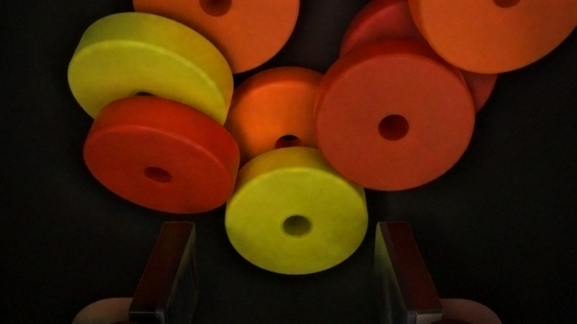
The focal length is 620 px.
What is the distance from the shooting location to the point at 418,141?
14.2cm

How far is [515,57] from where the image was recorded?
130 mm

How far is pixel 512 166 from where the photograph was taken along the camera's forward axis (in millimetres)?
159

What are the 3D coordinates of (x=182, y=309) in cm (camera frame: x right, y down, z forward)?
(-2.3, 3.2, 13.4)

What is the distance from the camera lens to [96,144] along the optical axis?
0.462 ft

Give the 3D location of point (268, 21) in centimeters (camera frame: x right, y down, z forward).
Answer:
(-0.4, -3.1, 13.7)

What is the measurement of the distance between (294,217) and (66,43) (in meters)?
0.07

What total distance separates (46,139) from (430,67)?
0.09 meters

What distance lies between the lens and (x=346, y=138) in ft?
0.47

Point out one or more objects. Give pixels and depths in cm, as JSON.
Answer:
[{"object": "yellow ring", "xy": [276, 198], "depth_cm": 15.1}, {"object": "red ring", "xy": [405, 71], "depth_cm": 13.2}]

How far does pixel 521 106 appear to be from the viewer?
15.5 cm

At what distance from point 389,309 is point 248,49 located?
0.07 metres

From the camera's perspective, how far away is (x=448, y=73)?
13.2 centimetres

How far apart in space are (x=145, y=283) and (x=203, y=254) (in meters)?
0.05

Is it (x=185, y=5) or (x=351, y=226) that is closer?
(x=185, y=5)

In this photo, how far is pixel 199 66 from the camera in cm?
13.0

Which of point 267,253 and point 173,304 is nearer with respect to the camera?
point 173,304

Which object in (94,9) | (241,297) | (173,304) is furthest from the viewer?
(241,297)
